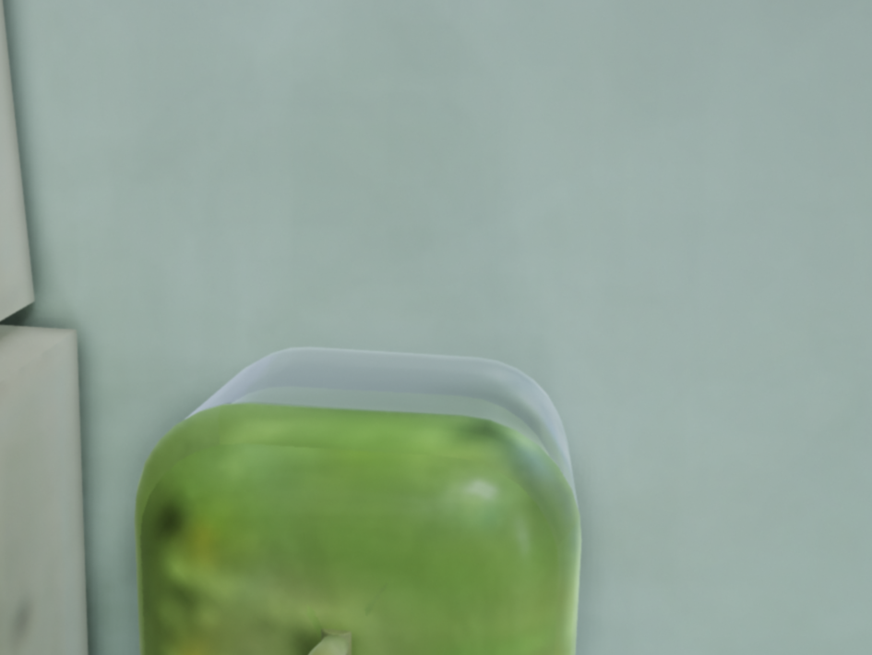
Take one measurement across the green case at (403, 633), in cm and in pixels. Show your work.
Actual size ≈ 4.4 cm
Edge pixels: (138, 619), (575, 643)
Size in the image = √((575 − 138)² + (643 − 619)²) = 438 px
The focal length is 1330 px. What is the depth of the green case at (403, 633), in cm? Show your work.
Depth = focal length × actual size / size in the image = 1330 × 4.4 / 438 = 13.4 cm
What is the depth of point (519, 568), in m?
0.126
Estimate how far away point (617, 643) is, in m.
0.172
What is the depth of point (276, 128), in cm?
16.2
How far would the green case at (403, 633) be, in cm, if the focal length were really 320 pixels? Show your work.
Depth = focal length × actual size / size in the image = 320 × 4.4 / 438 = 3.2 cm
